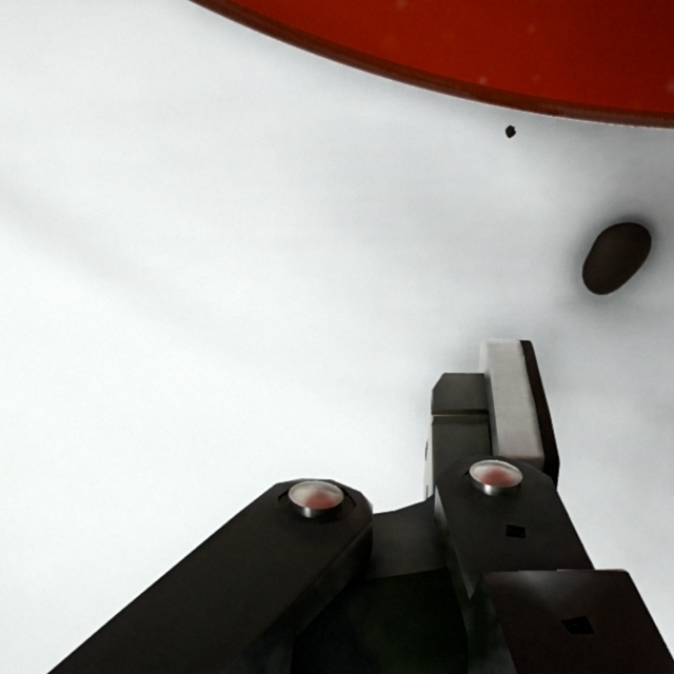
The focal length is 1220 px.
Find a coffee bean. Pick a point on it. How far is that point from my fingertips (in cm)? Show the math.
Where the fingertips would meet: at (614, 408), depth ≈ 17.0 cm
Coffee bean: at (607, 257), depth ≈ 17.5 cm
Forward = object depth − fingertip depth = 17.5 − 17.0 = 0.5 cm
Right of the fingertips ≈ 0.0 cm
Down from the fingertips ≈ -2.1 cm
Straight-line distance = √(forward² + right² + down²) = √(0.5² + 0.0² + (-2.1)²) = 2.2 cm
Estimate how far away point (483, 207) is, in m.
0.177
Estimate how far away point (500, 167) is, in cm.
17.3
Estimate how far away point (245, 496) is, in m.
0.210
